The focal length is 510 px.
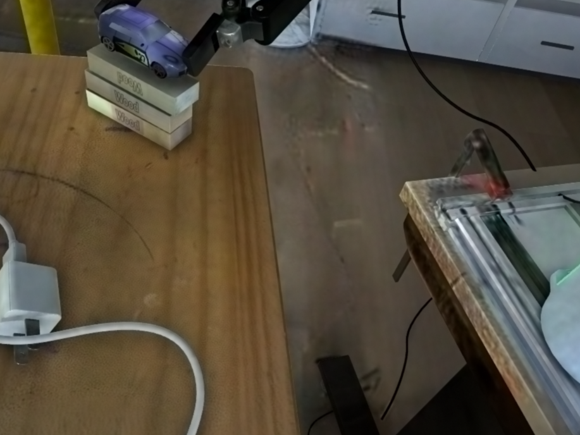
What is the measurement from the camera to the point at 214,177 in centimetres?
34.7

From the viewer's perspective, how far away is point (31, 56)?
40.0cm

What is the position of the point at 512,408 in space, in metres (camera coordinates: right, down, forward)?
(0.255, 0.220, 0.604)

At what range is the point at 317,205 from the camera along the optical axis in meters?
1.649

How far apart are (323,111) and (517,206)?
133.6 cm

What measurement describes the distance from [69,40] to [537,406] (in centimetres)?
206.4

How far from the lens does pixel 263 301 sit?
290 mm

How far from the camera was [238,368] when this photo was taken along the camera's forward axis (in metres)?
0.262

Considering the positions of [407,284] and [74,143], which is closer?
[74,143]

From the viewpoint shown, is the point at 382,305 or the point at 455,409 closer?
the point at 455,409

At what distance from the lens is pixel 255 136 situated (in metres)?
0.381

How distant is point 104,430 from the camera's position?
231 mm

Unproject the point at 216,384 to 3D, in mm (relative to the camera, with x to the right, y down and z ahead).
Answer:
(-37, 83, 254)

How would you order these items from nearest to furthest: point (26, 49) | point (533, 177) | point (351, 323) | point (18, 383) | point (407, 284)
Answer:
point (18, 383) → point (533, 177) → point (351, 323) → point (407, 284) → point (26, 49)

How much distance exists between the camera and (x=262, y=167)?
36.1 centimetres

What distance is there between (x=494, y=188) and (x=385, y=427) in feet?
2.430

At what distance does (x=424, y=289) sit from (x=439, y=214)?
84.5cm

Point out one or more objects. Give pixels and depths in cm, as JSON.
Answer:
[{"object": "toy car", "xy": [134, 24], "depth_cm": 31.7}, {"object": "wooden block", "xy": [133, 124], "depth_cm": 35.9}, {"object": "barrier post", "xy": [31, 6], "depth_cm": 108.7}]
